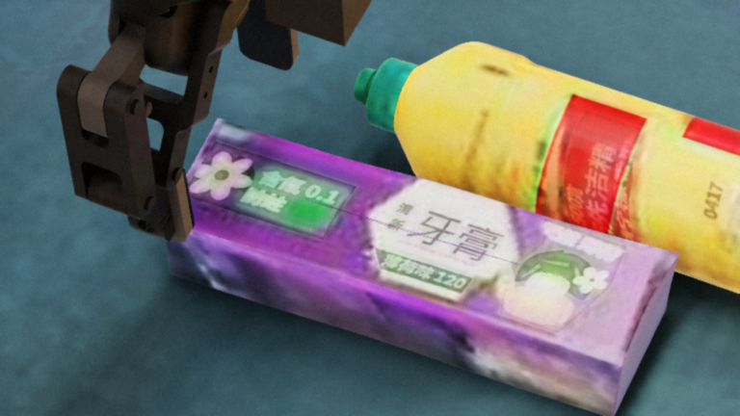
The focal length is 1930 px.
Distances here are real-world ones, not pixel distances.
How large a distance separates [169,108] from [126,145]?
36 mm

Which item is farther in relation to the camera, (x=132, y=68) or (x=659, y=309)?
(x=659, y=309)

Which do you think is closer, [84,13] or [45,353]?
[45,353]

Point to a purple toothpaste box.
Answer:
[321, 236]

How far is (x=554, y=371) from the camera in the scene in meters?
0.700

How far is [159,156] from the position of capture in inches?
25.26

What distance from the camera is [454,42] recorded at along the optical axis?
0.823 m

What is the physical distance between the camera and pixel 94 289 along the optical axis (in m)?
0.753

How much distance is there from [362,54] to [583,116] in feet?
0.440

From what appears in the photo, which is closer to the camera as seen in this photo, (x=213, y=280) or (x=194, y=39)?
(x=194, y=39)

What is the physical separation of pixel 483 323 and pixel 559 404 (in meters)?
0.049

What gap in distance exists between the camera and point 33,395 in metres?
0.726

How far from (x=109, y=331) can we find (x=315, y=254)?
0.091 m

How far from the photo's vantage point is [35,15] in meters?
0.840

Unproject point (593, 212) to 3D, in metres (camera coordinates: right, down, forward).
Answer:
(0.083, 0.002, 0.719)

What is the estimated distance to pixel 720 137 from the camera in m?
0.714

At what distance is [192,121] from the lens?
63.4cm

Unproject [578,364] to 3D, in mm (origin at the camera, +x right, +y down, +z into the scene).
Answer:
(75, 56, 689)
